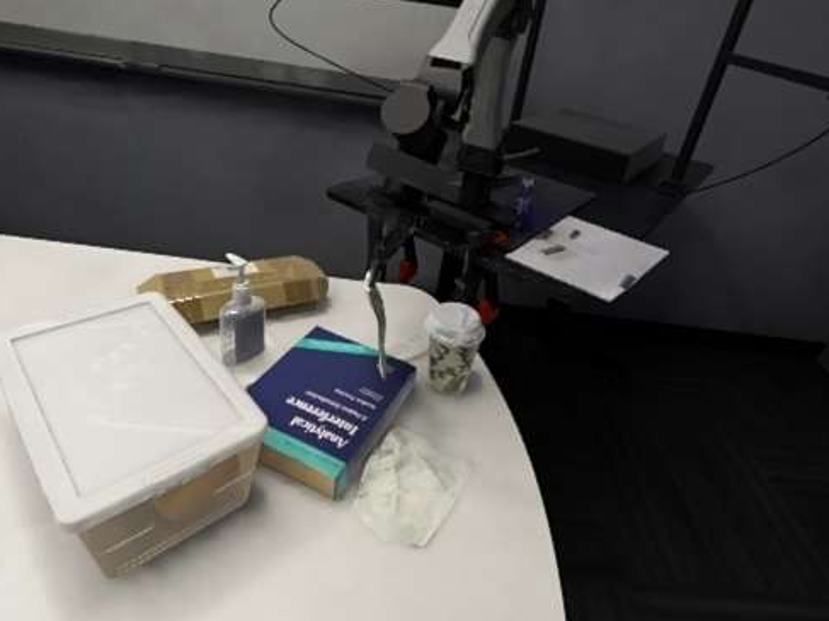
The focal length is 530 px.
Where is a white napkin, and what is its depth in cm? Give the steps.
Position in the image: (395, 492)
Opposite edges: (364, 467), (447, 511)
Size in the image = √((447 - 364)² + (511 - 467)²) = 94 px
True size ≈ 11.8 cm
Depth = focal length · true size / size in the image = 530 · 11.8 / 94 = 66.5 cm
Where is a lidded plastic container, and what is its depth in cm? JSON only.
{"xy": [188, 514], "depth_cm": 55.5}
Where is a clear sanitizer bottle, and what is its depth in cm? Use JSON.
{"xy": [251, 322], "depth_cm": 79.8}
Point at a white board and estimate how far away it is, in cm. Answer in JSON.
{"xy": [610, 259], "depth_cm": 100.7}
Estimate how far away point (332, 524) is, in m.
0.621
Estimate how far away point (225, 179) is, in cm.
202.6
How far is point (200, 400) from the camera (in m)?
0.599
